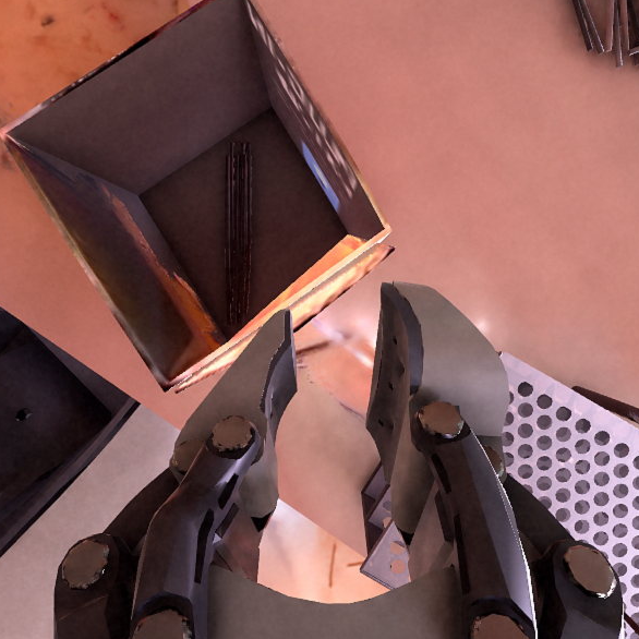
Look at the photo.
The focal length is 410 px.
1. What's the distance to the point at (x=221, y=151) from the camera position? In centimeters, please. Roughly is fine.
It's 29 cm away.
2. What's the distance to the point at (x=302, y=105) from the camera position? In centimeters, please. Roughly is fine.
It's 20 cm away.
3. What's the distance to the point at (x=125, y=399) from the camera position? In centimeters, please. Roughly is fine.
It's 62 cm away.
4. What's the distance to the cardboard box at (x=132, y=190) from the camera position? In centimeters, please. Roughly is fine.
It's 28 cm away.
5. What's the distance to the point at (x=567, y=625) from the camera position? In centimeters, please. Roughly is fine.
It's 6 cm away.
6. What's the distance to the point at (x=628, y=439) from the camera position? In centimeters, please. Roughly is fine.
It's 21 cm away.
